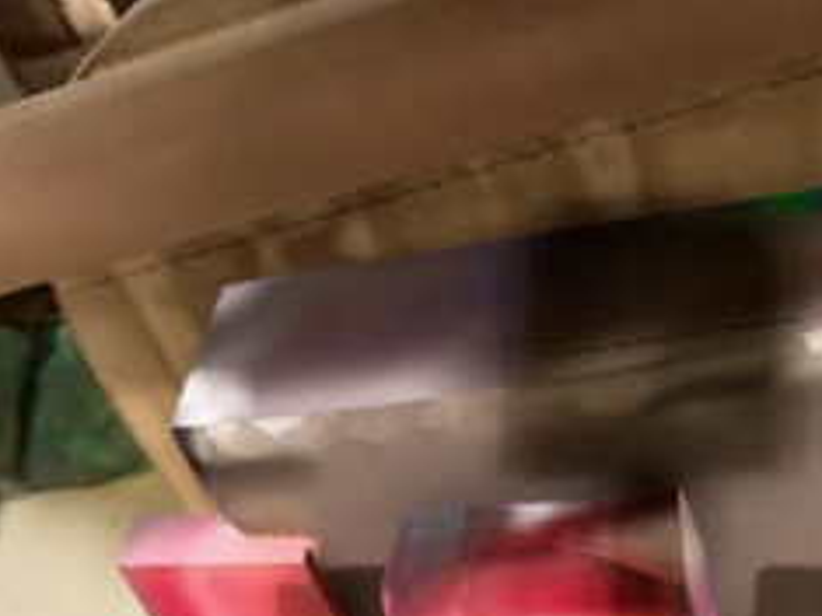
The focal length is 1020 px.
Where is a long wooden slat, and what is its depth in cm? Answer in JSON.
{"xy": [746, 1], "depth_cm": 14.7}
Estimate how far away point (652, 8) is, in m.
0.148
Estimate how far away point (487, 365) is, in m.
0.160
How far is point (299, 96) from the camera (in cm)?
15.5
